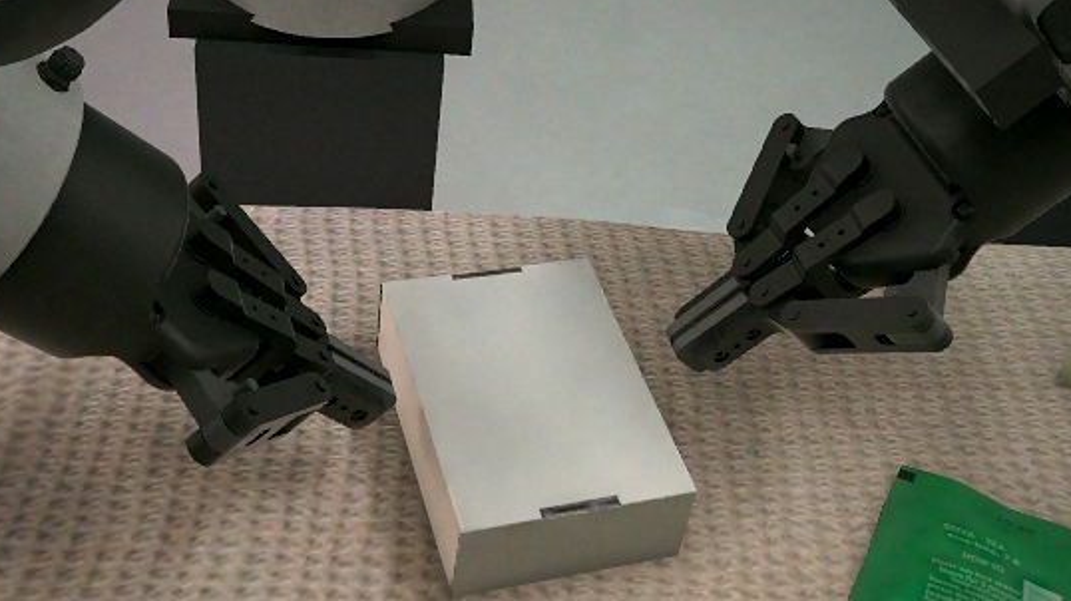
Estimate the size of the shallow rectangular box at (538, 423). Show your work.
Real size ≈ 13.5 cm
Endpoints: (492, 270), (583, 572)
Size in pixels = sqrt((583 - 492)^2 + (572 - 270)^2) = 315 px
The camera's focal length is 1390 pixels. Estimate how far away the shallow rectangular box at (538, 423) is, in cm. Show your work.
Depth = focal length * real size / size in pixels = 1390 * 13.5 / 315 = 59.6 cm
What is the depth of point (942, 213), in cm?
51.7
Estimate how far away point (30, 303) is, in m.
0.41
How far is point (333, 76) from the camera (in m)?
0.79
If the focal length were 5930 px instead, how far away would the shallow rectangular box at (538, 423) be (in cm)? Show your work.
Depth = focal length * real size / size in pixels = 5930 * 13.5 / 315 = 254.1 cm
